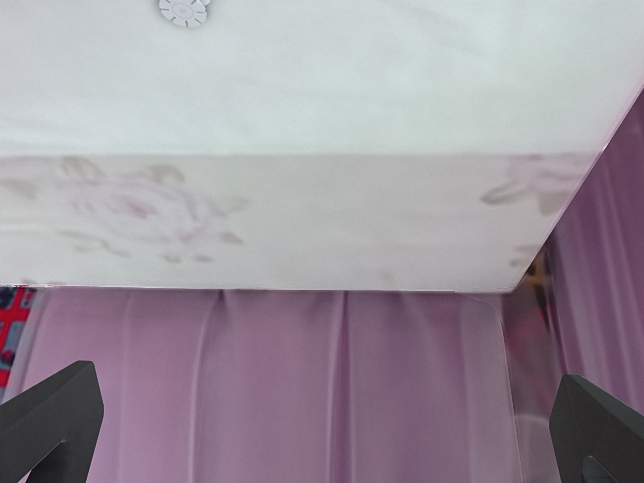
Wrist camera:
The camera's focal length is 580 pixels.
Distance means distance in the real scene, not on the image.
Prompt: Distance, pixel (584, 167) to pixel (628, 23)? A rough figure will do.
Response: Roughly 18 cm.

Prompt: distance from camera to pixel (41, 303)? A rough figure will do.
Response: Estimated at 88 cm.

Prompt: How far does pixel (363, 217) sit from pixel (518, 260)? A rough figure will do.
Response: Estimated: 23 cm.

